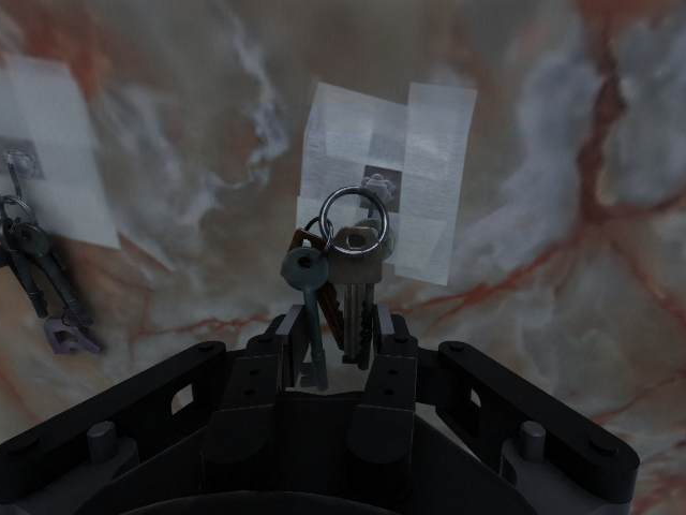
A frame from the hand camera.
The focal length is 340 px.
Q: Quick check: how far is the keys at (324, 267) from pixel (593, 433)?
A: Roughly 10.6 centimeters in a straight line.
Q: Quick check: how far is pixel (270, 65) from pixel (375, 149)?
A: Roughly 6.9 centimeters in a straight line.
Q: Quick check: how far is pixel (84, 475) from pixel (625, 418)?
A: Roughly 34.9 centimeters in a straight line.
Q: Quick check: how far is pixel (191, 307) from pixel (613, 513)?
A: Roughly 25.0 centimeters in a straight line.
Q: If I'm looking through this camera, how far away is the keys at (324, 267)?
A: Estimated at 14.9 centimeters.
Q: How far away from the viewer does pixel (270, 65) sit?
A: About 17.7 centimeters.
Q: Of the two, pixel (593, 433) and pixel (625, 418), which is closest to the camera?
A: Pixel (593, 433) is the nearer one.
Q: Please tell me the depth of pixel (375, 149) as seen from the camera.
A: It's roughly 18.9 centimeters from the lens.
